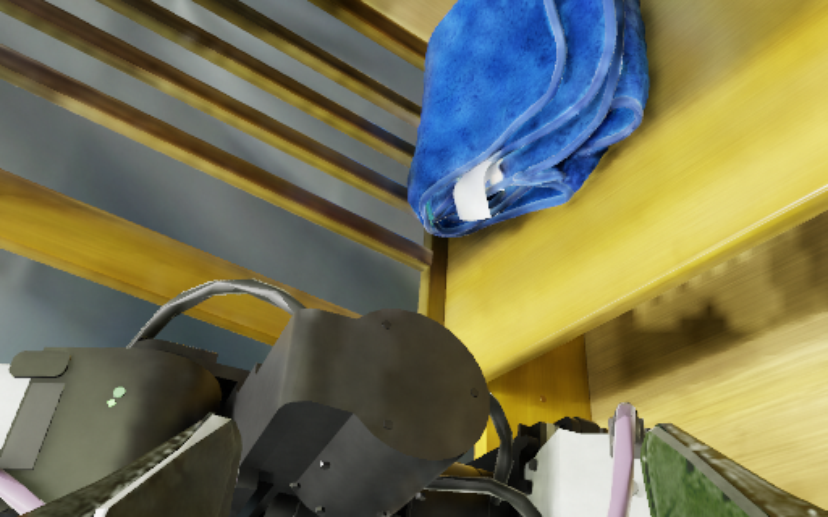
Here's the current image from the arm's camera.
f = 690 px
Depth of the blue folded towel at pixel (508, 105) from the viewer? Round it.
approx. 17 inches
How much approach distance remains between the fingertips and pixel (322, 353)? Round it.
approx. 2 inches
left or right of the gripper, the blue folded towel?
right
